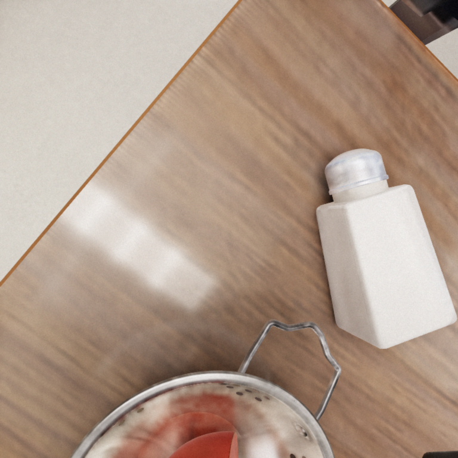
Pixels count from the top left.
Let me know the length of the white salt shaker. Tell me briefly.
In real life, the white salt shaker is about 7.6 cm long.
how wide would u say the white salt shaker is
Tell me briefly.
The white salt shaker is approximately 4.3 cm in width.
